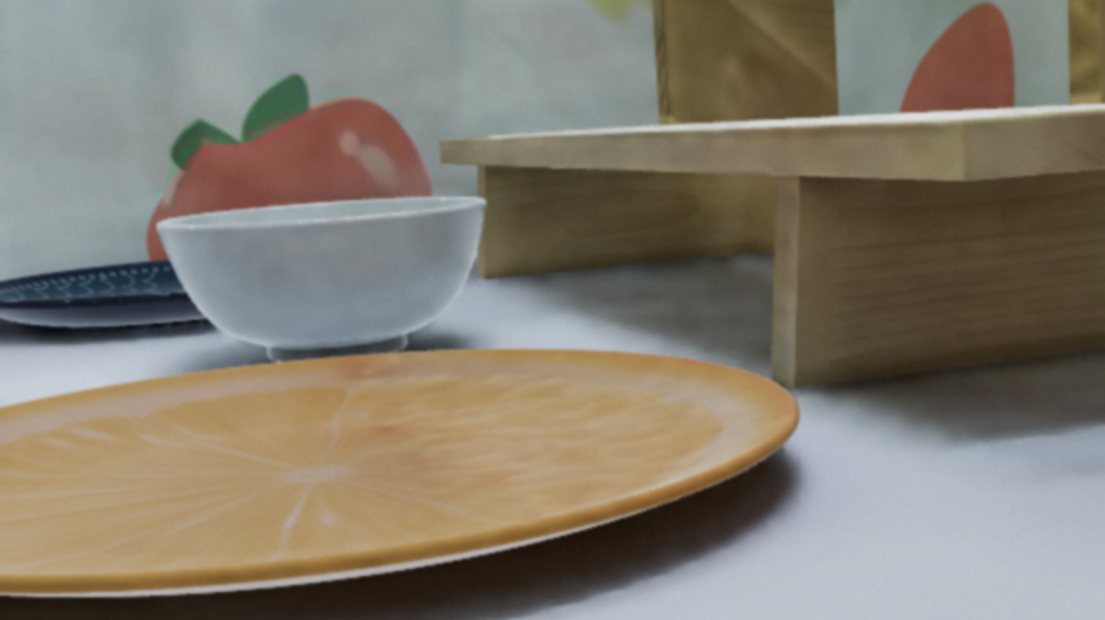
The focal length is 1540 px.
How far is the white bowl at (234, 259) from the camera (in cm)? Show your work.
True span ~ 9.3 cm
Opposite edges: (186, 291), (470, 268)
Apparent span = sqrt((470 - 186)**2 + (291 - 268)**2) = 285 px
Depth = focal length * true span / apparent span = 1540 * 9.3 / 285 = 50.3 cm
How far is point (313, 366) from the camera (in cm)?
42.6
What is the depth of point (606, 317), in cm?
58.9
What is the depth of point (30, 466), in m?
0.35
